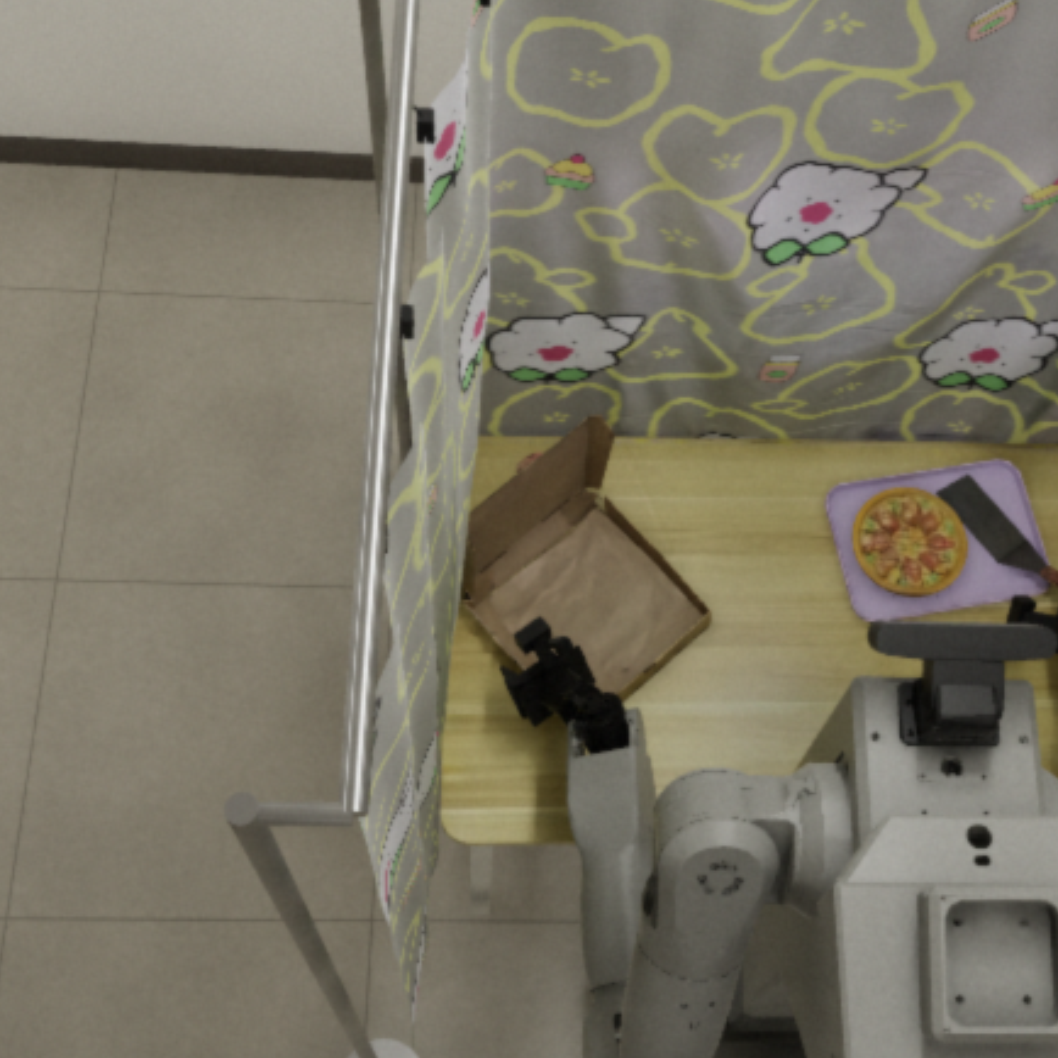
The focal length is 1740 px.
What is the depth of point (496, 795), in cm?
232.7
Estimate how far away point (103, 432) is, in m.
3.277
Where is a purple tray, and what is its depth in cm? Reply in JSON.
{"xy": [993, 476], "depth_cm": 260.9}
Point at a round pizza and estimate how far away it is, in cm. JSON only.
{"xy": [900, 547], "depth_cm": 252.7}
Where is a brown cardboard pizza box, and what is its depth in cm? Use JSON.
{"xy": [510, 513], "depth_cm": 232.9}
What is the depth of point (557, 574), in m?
2.463
